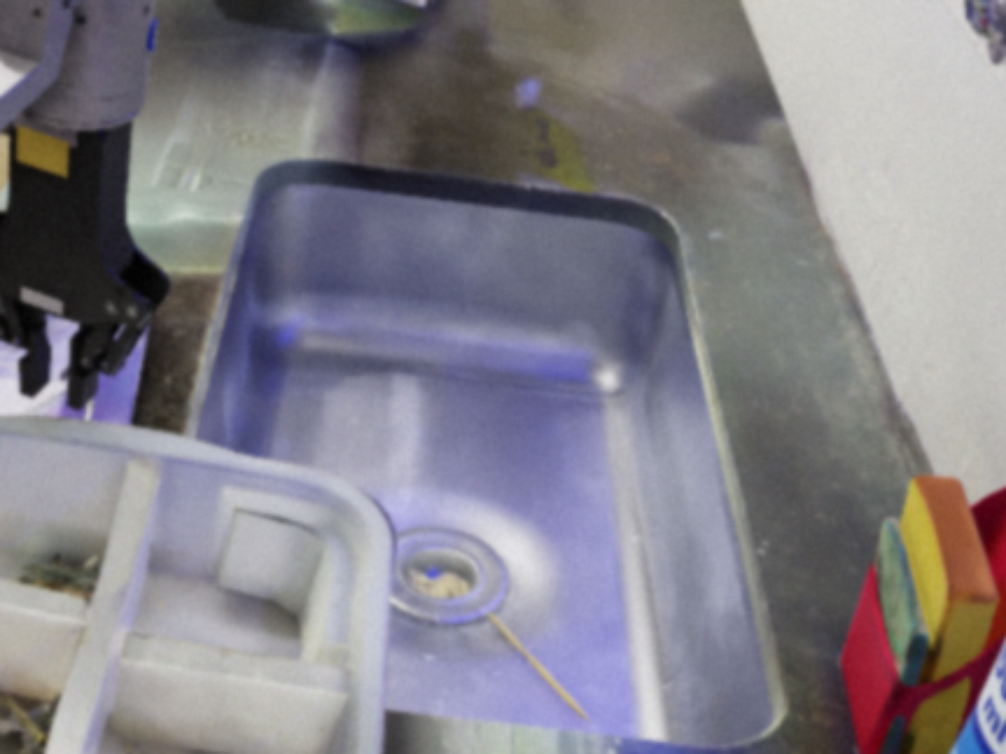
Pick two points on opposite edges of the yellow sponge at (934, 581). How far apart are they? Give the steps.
Real span ≈ 8.5 cm
Endpoints: (910, 484), (956, 669)
Span in the image = √((956 − 910)² + (669 − 484)²) = 191 px
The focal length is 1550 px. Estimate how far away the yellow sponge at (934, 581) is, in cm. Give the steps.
Distance from the camera = focal length × real span ÷ span in the image = 1550 × 8.5 ÷ 191 = 69.0 cm
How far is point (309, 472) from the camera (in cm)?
70.9
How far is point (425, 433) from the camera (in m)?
1.096
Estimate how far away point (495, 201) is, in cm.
112.6
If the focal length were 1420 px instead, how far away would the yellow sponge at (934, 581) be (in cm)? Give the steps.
Distance from the camera = focal length × real span ÷ span in the image = 1420 × 8.5 ÷ 191 = 63.2 cm
